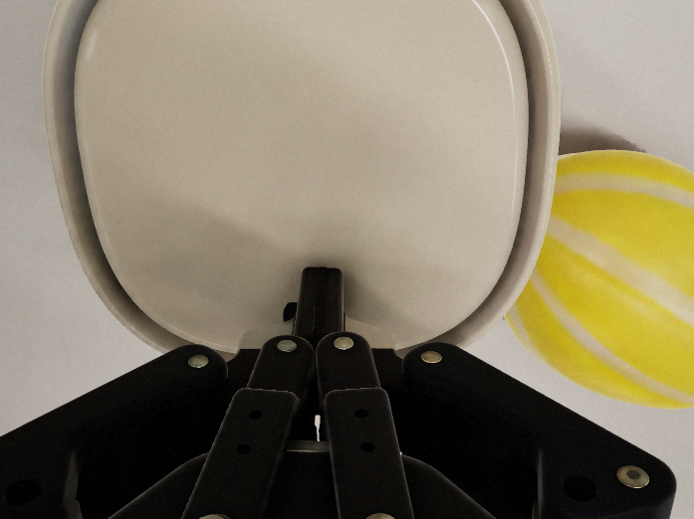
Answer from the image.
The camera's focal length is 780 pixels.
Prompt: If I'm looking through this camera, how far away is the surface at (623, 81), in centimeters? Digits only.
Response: 32.8

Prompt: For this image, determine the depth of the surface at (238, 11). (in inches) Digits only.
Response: 7.1

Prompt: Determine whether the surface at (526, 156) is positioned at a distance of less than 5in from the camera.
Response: Nope

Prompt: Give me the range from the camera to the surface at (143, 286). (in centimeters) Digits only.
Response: 21.3

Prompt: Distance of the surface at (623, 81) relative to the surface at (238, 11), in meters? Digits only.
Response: 0.205

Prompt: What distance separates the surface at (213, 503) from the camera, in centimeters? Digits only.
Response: 12.1

